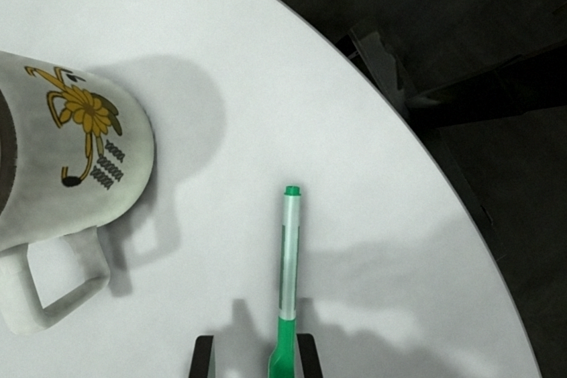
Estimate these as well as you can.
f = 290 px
Does the end effector need a leftward or rightward shift to align with the green marker at (286, 262)?
(A) left (B) right
Answer: B
Does the end effector need a leftward or rightward shift to align with the spot at (105, 24)?
(A) left (B) right
Answer: A
How far from the camera would you say the green marker at (286, 262) is?
(A) 19 mm (B) 80 mm (C) 163 mm (D) 39 mm
Answer: C
How far away along the pointing direction is the spot at (105, 24) from the gripper fingertips?
(A) 583 mm (B) 311 mm (C) 89 mm (D) 166 mm
Answer: C
Up or down in my own frame, to aim at the green marker at (286, 262)?
(A) down (B) up
Answer: B
The spot at (105, 24) relative to the end effector axis, up/down, as seen from the wrist camera?
(A) down: 145 mm (B) up: 145 mm
Answer: B
